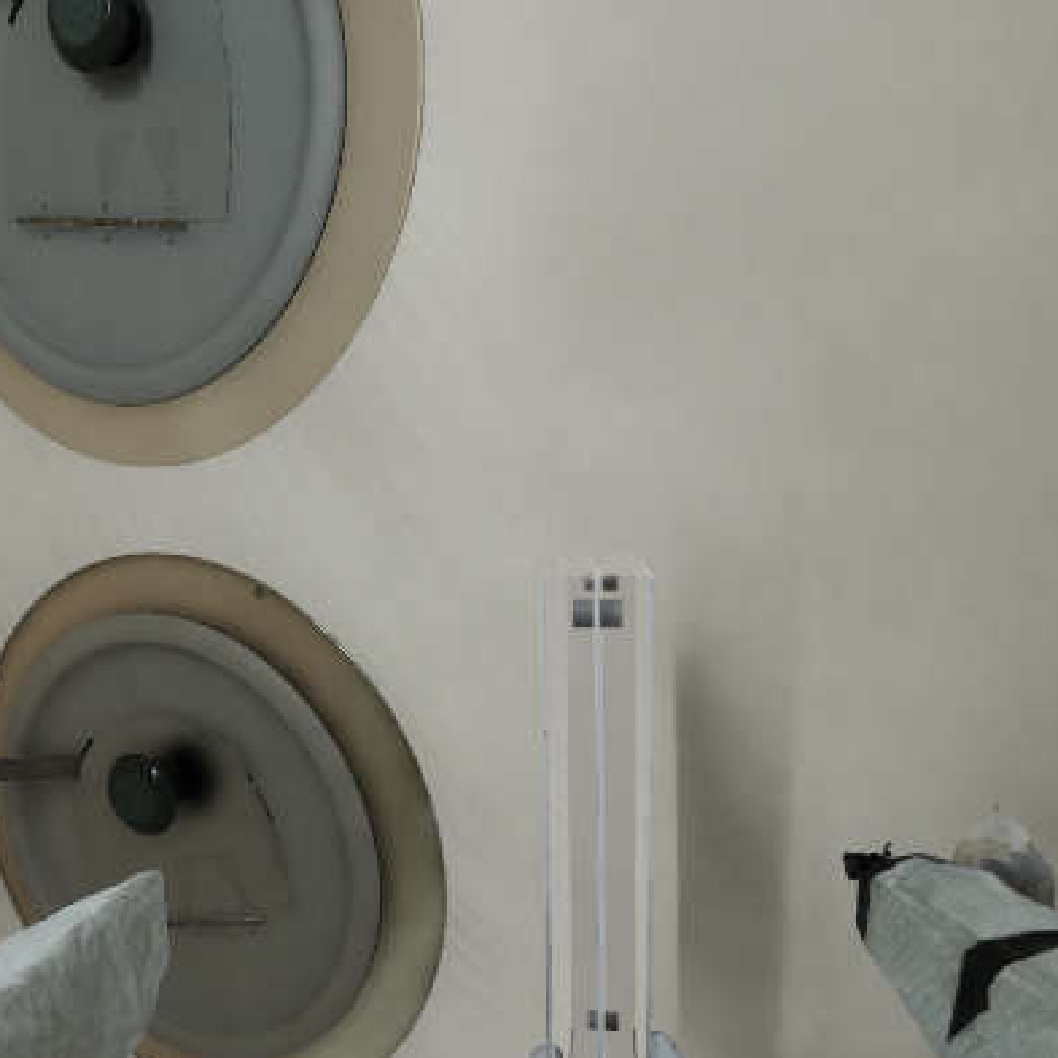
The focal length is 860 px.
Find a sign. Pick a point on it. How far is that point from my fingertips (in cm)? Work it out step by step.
Where the fingertips would meet: pixel (530, 908), depth ≈ 10.7 cm
Sign: pixel (585, 884), depth ≈ 17.6 cm
Ahead = object depth - fingertip depth = 17.6 - 10.7 = 6.9 cm
Right of the fingertips ≈ 1.2 cm
Down from the fingertips ≈ 1.6 cm
Straight-line distance = sqrt(ahead^2 + right^2 + down^2) = sqrt(6.9^2 + 1.2^2 + 1.6^2) = 7.2 cm
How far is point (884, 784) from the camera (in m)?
0.319
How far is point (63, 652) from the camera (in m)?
0.446
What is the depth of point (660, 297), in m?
0.315
